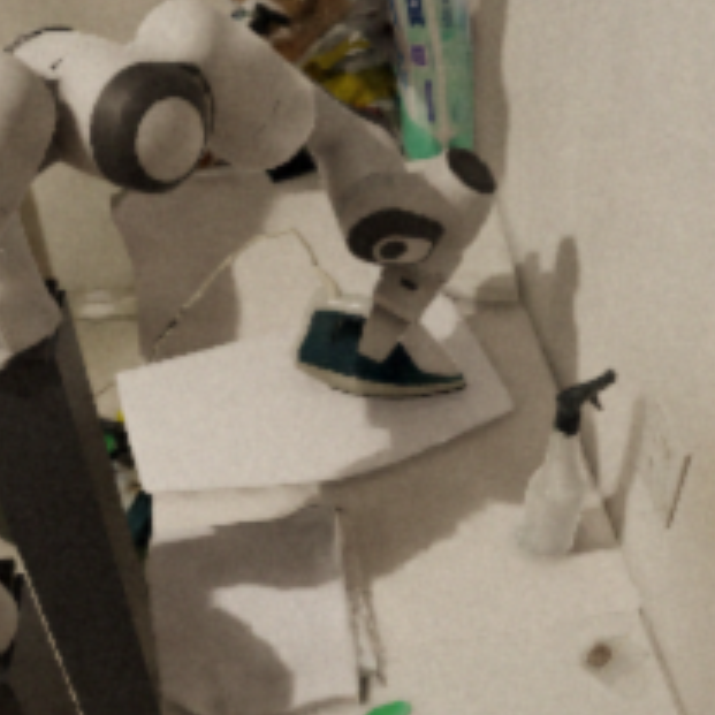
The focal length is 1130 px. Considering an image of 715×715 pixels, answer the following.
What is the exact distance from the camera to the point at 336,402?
153.2 centimetres

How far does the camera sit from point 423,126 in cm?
190.6

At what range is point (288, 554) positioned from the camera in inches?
51.19

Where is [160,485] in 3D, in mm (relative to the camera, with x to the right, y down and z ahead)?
(-248, 163, 1422)

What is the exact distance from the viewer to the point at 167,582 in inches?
50.61

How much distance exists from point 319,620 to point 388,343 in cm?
36.1

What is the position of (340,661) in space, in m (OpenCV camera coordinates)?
(-0.019, 0.328, 1.187)

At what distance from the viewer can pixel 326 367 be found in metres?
1.528

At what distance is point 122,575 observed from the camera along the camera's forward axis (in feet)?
5.871

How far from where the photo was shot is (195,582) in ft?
4.181

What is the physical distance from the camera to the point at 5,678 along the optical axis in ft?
3.607

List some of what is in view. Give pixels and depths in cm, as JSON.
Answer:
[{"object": "white wall socket", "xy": [661, 464], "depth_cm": 117.3}, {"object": "folded white cloth", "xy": [281, 592], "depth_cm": 124.8}, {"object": "spray bottle", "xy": [550, 481], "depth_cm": 125.6}]
